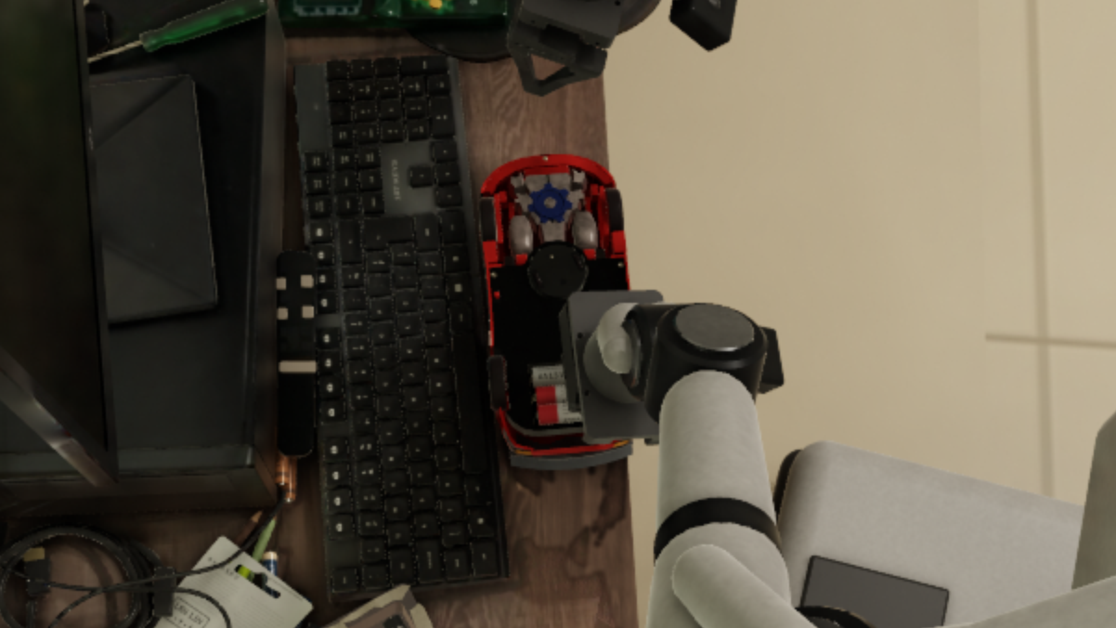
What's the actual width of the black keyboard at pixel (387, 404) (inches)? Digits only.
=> 4.9
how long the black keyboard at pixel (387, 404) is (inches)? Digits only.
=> 16.6
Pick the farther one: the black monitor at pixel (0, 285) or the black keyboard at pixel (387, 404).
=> black keyboard
